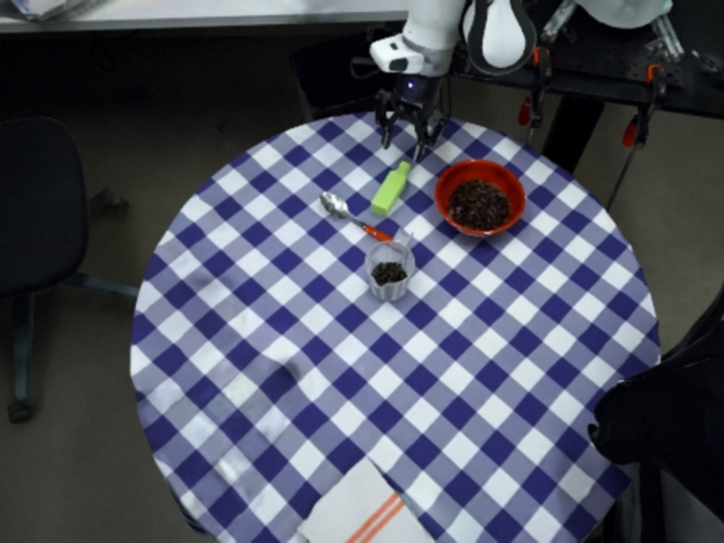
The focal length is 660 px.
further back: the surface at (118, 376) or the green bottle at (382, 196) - The surface at (118, 376)
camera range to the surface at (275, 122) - 2.3 m
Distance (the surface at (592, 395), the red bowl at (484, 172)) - 0.5 m
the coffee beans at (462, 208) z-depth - 1.2 m
